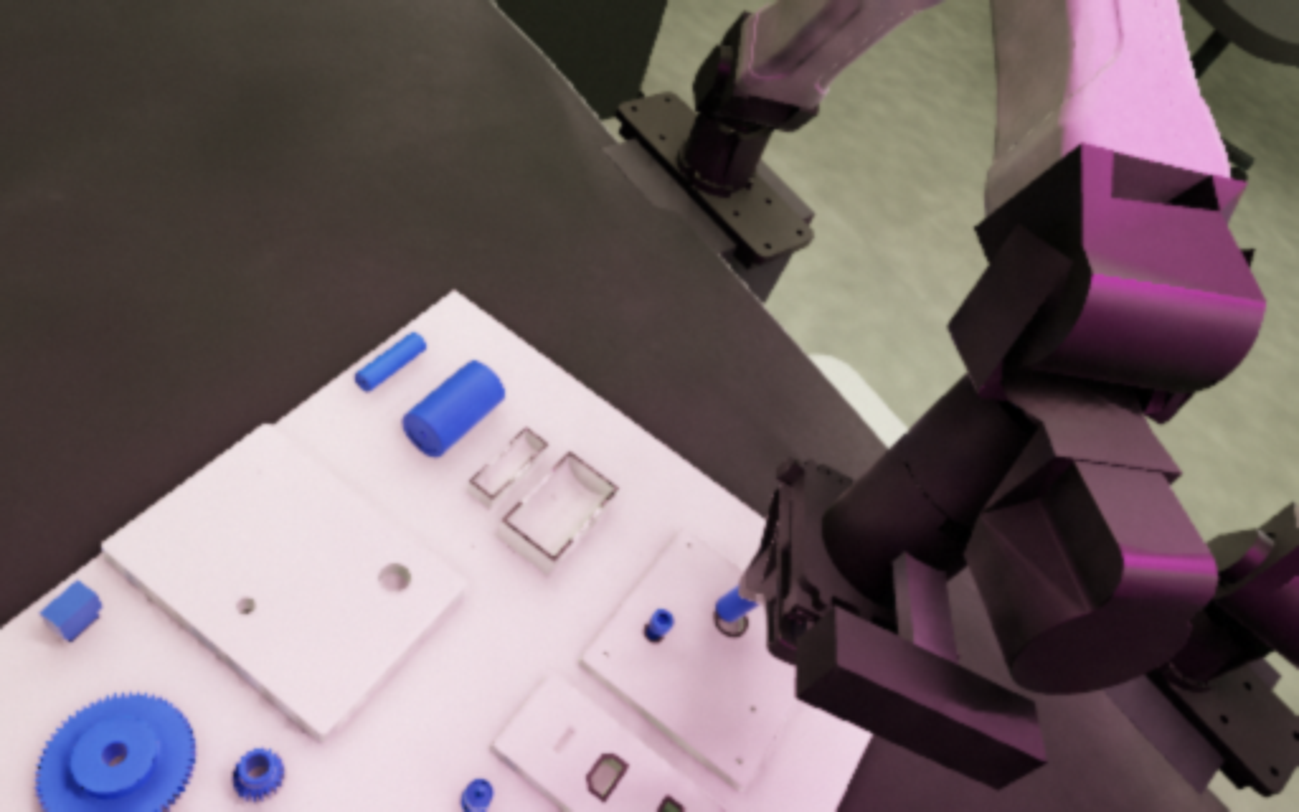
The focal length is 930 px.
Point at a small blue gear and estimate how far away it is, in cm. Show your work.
Location: (239, 782)
Edge pixels: (231, 773), (283, 773)
Size in the image = 283 - 231 = 52 px
True size: about 2.2 cm
Distance = focal length * true size / size in the image = 930 * 2.2 / 52 = 39.3 cm
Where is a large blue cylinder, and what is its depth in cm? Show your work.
Location: (457, 402)
Edge pixels: (413, 443), (494, 371)
Size in the image = sqrt((494 - 413)^2 + (443 - 371)^2) = 108 px
True size: about 6.5 cm
Distance = focal length * true size / size in the image = 930 * 6.5 / 108 = 56.0 cm
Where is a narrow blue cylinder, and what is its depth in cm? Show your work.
Location: (364, 379)
Edge pixels: (358, 385), (422, 337)
Size in the image = sqrt((422 - 358)^2 + (385 - 337)^2) = 80 px
True size: about 5.1 cm
Distance = focal length * true size / size in the image = 930 * 5.1 / 80 = 59.3 cm
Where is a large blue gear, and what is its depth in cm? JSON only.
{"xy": [145, 742], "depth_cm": 41.2}
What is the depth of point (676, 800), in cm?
47.4
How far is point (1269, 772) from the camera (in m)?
0.594
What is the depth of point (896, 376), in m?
1.827
